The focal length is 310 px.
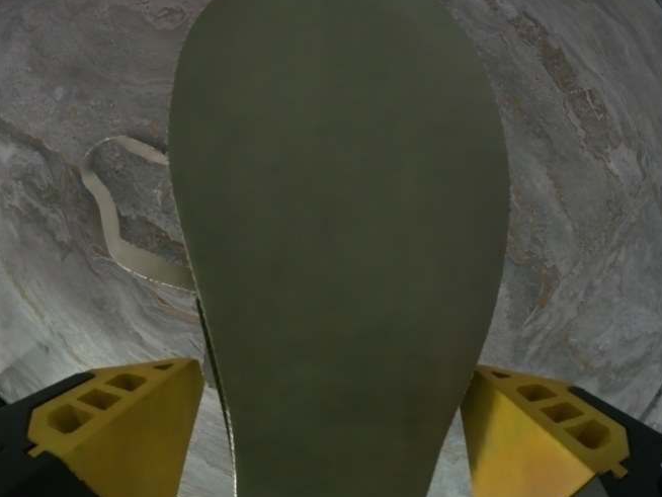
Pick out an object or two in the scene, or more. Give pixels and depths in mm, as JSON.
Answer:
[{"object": "olive green shoe", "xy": [373, 330], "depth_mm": 77}, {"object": "lace", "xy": [160, 267], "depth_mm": 94}]

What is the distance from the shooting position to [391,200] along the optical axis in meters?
0.076

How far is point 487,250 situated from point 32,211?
10.56 inches

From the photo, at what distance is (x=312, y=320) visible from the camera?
7.7 cm

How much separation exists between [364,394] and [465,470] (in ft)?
0.814

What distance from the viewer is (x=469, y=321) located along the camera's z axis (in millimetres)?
76

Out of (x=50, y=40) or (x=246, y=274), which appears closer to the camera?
(x=246, y=274)

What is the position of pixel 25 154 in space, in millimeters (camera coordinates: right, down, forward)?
(-220, -69, 134)

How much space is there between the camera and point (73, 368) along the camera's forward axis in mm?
178

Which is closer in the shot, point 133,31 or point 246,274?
point 246,274

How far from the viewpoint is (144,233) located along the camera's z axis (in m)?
0.153

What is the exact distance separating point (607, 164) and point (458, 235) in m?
0.190

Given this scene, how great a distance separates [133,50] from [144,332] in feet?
0.582

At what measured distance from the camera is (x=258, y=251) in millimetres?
76

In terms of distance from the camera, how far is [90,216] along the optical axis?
148 millimetres

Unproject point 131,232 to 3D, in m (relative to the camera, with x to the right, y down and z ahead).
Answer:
(-0.117, -0.010, 0.152)

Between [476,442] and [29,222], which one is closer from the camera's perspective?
[476,442]

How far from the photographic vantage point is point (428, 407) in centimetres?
7.7
